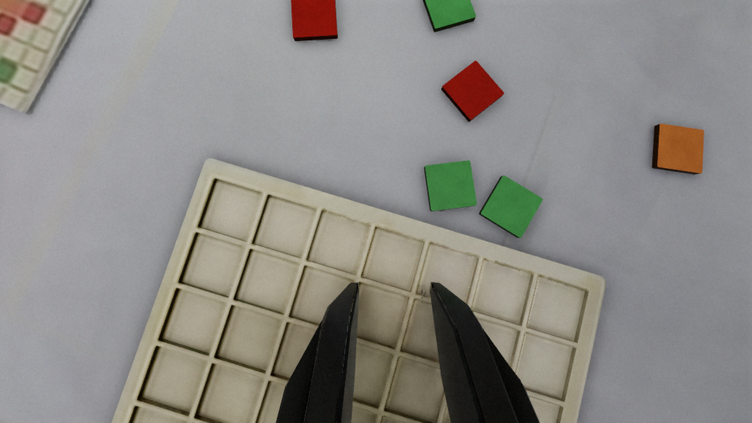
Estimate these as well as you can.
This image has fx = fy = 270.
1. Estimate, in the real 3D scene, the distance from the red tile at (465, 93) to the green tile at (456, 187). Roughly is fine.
about 2 inches
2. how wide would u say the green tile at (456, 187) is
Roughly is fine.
about 1 inch
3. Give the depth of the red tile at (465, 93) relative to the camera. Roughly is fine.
about 6 inches
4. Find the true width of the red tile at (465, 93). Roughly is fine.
about 1 inch
